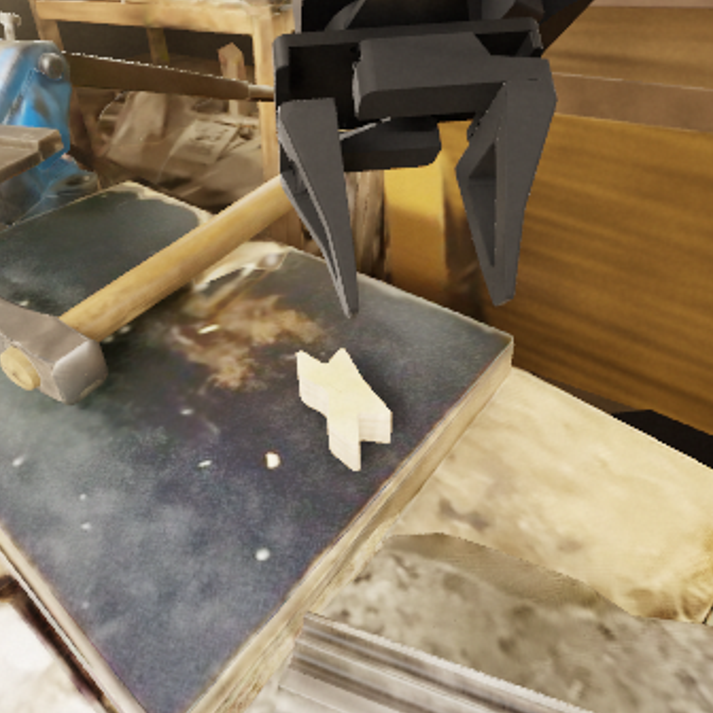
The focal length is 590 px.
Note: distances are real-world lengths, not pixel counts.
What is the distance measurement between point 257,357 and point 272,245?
0.11 metres

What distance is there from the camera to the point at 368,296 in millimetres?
336

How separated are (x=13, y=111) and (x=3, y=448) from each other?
0.30 m

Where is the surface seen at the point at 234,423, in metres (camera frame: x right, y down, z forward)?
(-0.056, 0.028, 0.265)

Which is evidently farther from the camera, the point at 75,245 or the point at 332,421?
the point at 75,245

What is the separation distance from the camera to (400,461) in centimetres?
25.0

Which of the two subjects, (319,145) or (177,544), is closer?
(319,145)

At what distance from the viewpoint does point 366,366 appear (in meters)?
0.29

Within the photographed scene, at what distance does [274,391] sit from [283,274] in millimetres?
100

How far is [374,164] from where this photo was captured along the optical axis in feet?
0.86

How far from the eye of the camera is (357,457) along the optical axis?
24.0 centimetres

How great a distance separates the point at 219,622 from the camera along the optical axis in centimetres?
20.1

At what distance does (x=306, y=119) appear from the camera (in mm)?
197

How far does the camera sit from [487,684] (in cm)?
12.5

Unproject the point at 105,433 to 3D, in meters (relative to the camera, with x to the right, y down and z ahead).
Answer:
(-0.114, 0.033, 0.260)

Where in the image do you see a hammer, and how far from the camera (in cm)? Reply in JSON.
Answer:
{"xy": [66, 363], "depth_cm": 25.6}

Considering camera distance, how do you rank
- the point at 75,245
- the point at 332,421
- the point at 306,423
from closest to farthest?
the point at 332,421, the point at 306,423, the point at 75,245

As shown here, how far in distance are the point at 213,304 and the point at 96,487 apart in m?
0.13
